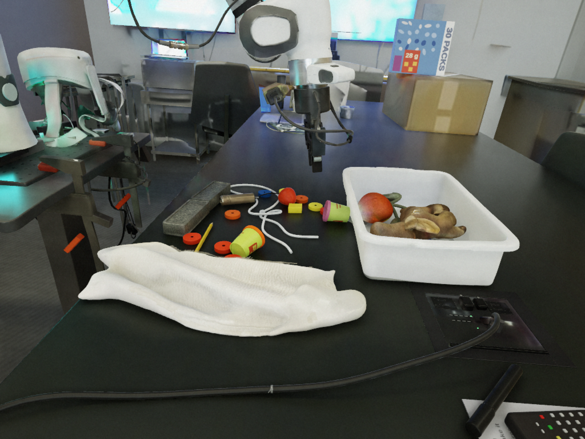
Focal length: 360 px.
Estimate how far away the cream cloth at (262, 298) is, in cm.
54.9
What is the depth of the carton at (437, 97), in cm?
172.3
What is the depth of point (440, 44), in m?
1.710
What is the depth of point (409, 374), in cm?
45.8
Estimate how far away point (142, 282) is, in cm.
56.2
